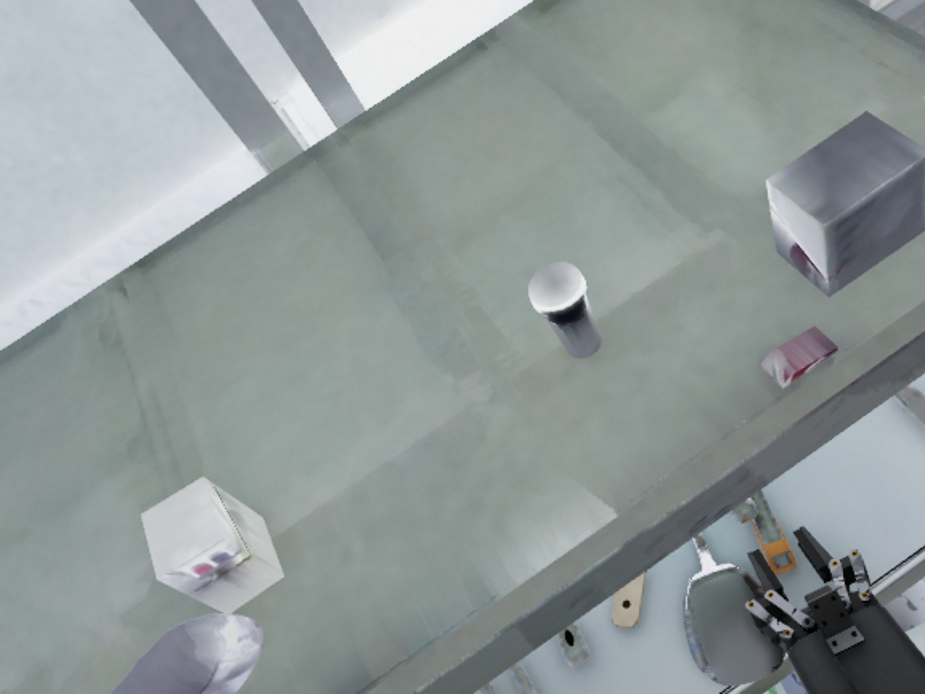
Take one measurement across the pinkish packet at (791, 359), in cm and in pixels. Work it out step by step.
True size ≈ 4.2 cm
Edges: (769, 375), (826, 335)
Size in pixels = √((826 − 769)² + (375 − 335)²) = 70 px
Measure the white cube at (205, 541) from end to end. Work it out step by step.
True size ≈ 8.4 cm
Edges: (175, 493), (244, 603)
Size in pixels = √((244 − 175)² + (603 − 493)²) = 130 px
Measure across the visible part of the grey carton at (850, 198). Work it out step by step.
True size ≈ 8.5 cm
Edges: (814, 146), (890, 255)
Size in pixels = √((890 − 814)² + (255 − 146)²) = 133 px
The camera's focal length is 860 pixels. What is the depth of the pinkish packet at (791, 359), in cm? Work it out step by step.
Depth = focal length × true size / size in pixels = 860 × 4.2 / 70 = 51.6 cm
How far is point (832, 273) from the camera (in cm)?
51.7
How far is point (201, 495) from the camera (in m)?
0.521
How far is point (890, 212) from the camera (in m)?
0.504
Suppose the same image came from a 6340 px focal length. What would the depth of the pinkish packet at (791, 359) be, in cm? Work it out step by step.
Depth = focal length × true size / size in pixels = 6340 × 4.2 / 70 = 380.4 cm
